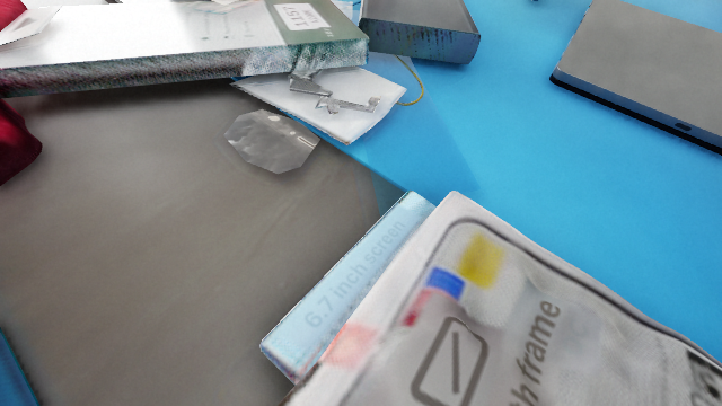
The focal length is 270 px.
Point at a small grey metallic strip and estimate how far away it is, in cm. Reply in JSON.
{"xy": [331, 107], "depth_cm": 14.1}
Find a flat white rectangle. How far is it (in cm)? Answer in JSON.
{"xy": [361, 82], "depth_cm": 16.1}
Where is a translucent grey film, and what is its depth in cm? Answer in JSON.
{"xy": [287, 152], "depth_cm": 13.1}
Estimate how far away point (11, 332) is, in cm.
8.1
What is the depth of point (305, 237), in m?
0.11
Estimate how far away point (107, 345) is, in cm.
8.2
